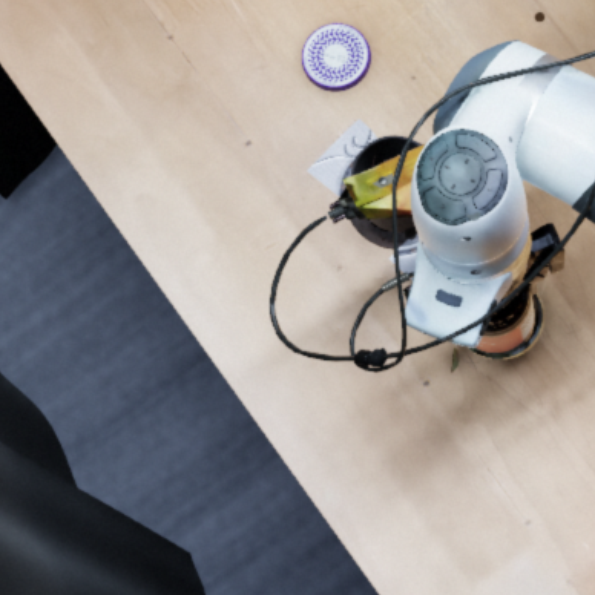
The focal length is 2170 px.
> Measure the surface at (519, 91) to the surface at (302, 115), straight line.
About 0.48 meters, straight-line.
> How far away does the surface at (310, 338) sit from the point where this was shot?
I'd say 2.03 meters.
> What is the distance between the camera and the surface at (132, 575)?
About 2.41 meters.
> Guess how far the surface at (519, 91) is from the lens.
That's 1.63 meters.
> Could you check which is nearer to the camera, the surface at (381, 365) or the surface at (376, 287)?
The surface at (381, 365), I think.
